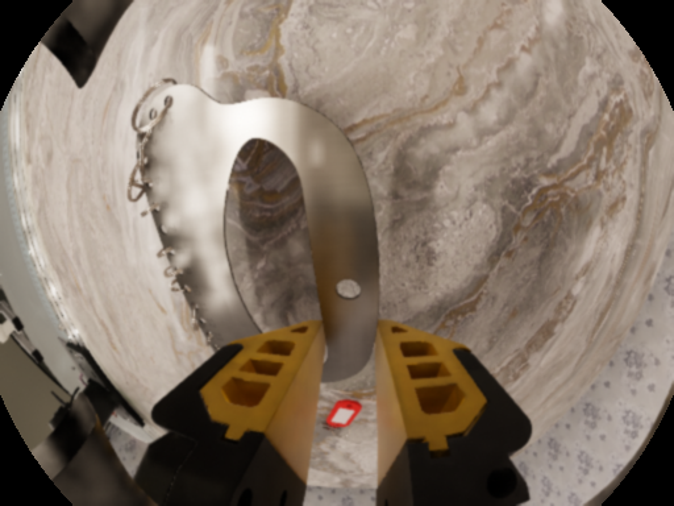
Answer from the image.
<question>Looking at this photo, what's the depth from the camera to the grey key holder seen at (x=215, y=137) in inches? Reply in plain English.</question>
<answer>The range from the camera to the grey key holder seen at (x=215, y=137) is 2.4 inches.</answer>
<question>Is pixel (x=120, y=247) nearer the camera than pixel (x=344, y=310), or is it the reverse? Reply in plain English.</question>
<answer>Of the two, pixel (x=120, y=247) and pixel (x=344, y=310), the one nearest the camera is pixel (x=344, y=310).</answer>
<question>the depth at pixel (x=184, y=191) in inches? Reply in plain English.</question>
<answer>Along the camera's viewing axis, pixel (x=184, y=191) is 2.9 inches out.</answer>
